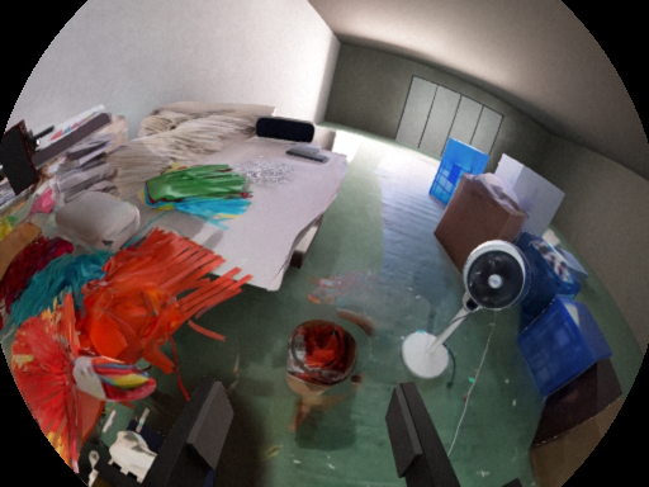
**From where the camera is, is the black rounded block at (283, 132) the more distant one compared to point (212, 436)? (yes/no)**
yes

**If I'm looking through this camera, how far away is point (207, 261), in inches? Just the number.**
13.4

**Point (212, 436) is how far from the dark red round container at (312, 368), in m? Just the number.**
0.857

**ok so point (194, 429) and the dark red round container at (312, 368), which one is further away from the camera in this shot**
dark red round container at (312, 368)

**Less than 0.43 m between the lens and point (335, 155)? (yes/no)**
no

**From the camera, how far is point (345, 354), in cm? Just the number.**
86.3

